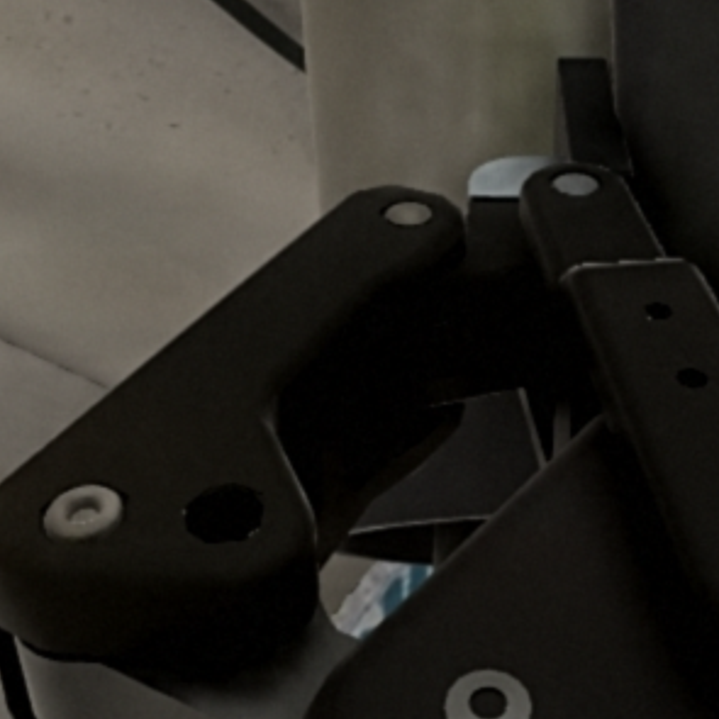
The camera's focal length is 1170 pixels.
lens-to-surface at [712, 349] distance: 3.5 in
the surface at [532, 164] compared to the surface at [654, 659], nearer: The surface at [654, 659]
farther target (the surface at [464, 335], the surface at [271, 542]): The surface at [464, 335]
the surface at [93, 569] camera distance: 3.2 in
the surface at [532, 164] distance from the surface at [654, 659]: 2.9 in
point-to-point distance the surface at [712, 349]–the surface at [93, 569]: 1.9 in
